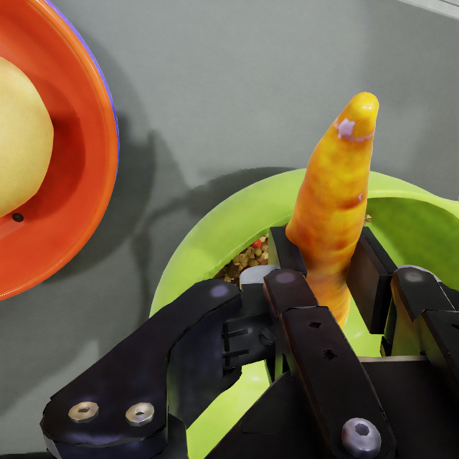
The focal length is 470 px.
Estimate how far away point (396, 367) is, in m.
0.097
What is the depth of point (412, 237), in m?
0.284
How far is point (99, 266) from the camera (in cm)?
27.4
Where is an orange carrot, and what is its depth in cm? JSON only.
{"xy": [336, 185], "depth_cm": 12.6}
